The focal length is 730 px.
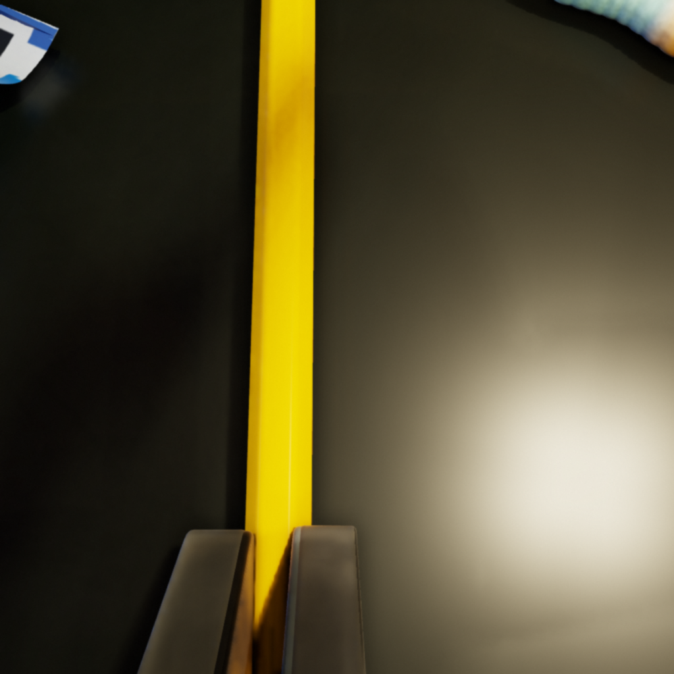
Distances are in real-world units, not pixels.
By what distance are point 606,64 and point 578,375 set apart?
50 mm

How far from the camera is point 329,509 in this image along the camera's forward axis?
95 mm

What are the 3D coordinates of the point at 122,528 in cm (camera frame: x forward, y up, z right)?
(9.5, -2.5, -2.8)

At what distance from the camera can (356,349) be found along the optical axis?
0.101m

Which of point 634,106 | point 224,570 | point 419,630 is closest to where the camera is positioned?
point 224,570

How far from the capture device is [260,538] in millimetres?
78

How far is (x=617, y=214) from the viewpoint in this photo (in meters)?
0.106

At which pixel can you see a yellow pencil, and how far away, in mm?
(276,228), 87 mm

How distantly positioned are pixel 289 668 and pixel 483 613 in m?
0.042

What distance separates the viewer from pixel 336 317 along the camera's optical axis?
0.103m

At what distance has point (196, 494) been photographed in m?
0.096

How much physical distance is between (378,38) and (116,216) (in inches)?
1.96

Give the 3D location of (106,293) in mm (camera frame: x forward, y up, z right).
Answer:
(105, 6, -33)

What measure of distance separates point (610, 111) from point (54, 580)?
103 mm

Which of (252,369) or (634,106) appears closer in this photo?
(252,369)

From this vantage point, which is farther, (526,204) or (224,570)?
(526,204)

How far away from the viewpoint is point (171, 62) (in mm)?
115

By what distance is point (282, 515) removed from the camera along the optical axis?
0.078m
